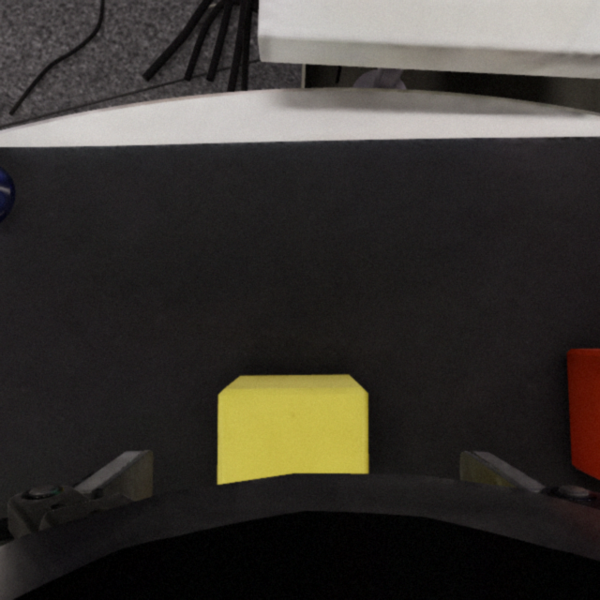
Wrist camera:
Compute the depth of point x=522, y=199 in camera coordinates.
around 217 millimetres
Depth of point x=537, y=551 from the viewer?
around 25 millimetres
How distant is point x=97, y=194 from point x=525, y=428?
around 211 millimetres
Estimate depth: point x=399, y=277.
around 215 millimetres
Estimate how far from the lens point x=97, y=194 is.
around 216 millimetres
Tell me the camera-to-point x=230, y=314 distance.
around 214 millimetres
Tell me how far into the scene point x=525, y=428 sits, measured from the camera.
around 212 millimetres
